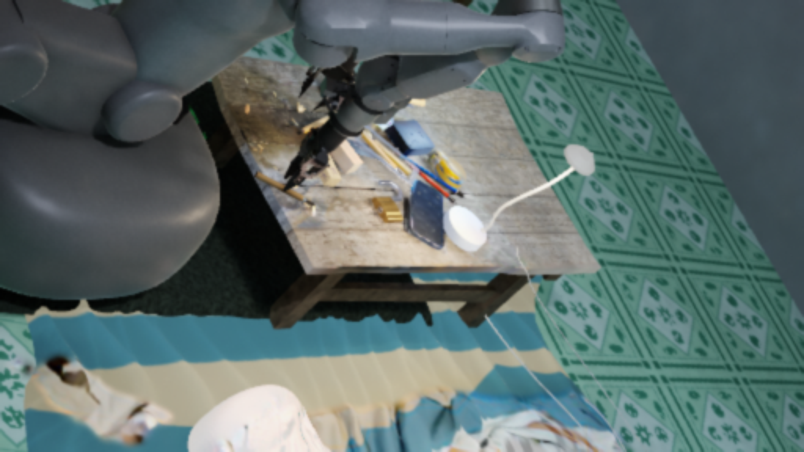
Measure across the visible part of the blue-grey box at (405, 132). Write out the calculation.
Real size ≈ 9.0 cm
Opposite edges: (397, 120), (421, 155)
Size in the image = √((421 - 397)² + (155 - 120)²) = 42 px
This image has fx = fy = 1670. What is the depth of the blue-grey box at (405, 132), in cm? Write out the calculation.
Depth = focal length × real size / size in the image = 1670 × 9.0 / 42 = 357.9 cm
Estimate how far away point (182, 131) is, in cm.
309.8
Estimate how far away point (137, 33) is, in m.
2.811
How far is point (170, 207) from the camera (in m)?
2.943
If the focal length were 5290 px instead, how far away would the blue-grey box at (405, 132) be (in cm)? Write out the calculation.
Depth = focal length × real size / size in the image = 5290 × 9.0 / 42 = 1133.6 cm
